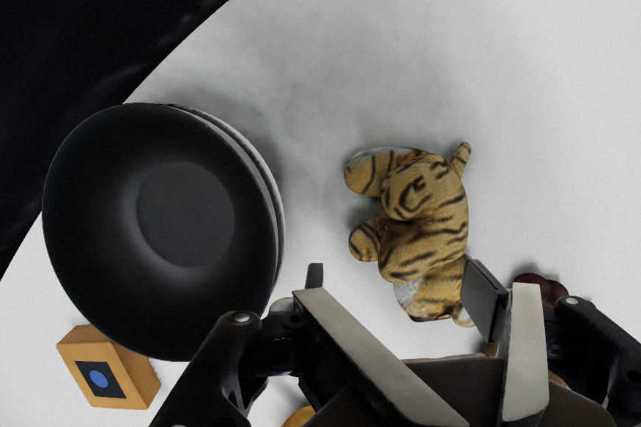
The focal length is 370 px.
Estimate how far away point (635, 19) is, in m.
0.208
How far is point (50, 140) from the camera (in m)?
0.275
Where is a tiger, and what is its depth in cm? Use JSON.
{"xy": [434, 244], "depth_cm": 22.3}
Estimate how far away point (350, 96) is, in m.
0.259
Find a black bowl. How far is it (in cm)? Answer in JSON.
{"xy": [146, 238], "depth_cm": 28.1}
